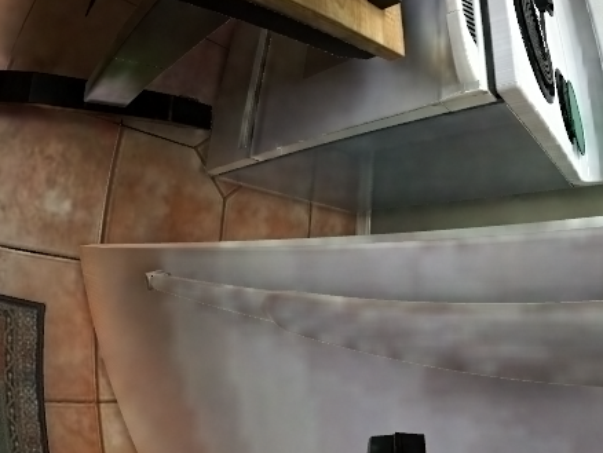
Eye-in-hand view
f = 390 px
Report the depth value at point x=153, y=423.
Approximately 0.614 meters.
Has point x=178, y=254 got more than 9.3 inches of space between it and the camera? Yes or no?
Yes.
